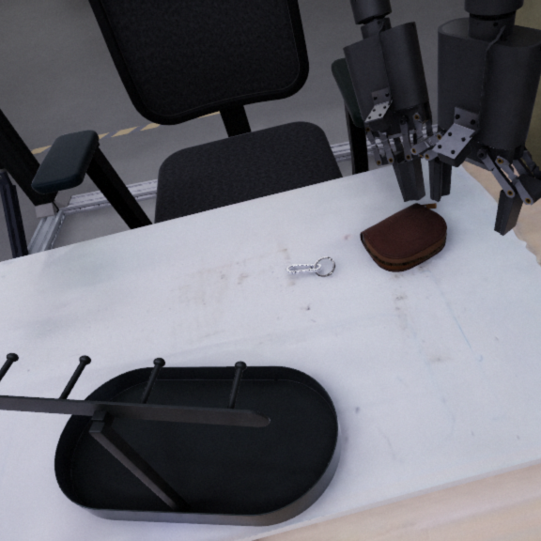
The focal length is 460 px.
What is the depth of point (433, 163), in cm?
52.3
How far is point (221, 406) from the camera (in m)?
0.514
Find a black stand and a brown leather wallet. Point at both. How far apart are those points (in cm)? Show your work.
Black stand: pixel (150, 455), depth ≈ 48.7 cm
Brown leather wallet: pixel (392, 237), depth ≈ 62.1 cm
Difference in the image plane ≈ 36.7 cm
Depth difference = 62.1 - 48.7 = 13.4 cm
Straight-line distance = sqrt(difference in the image plane^2 + depth difference^2) = sqrt(36.7^2 + 13.4^2) = 39.1 cm
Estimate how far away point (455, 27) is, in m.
0.413
